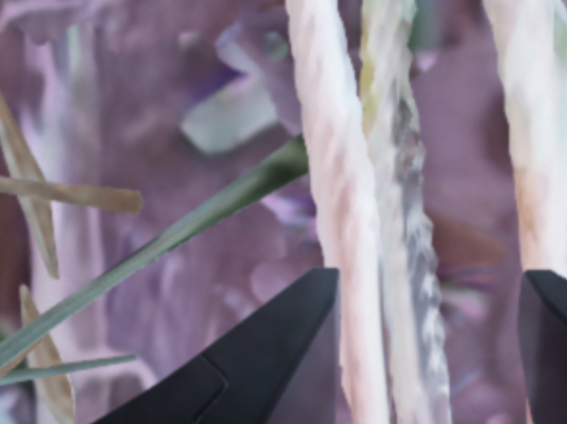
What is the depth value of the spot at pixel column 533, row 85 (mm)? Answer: Approx. 232 millimetres
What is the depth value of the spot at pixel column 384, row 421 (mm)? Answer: Approx. 260 millimetres
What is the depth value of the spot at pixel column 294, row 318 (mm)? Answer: Approx. 91 millimetres
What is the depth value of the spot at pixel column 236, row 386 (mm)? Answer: Approx. 74 millimetres
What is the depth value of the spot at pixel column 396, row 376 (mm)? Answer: Approx. 263 millimetres
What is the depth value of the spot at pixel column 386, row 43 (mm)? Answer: Approx. 252 millimetres
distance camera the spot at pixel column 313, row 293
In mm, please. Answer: Approx. 99 millimetres
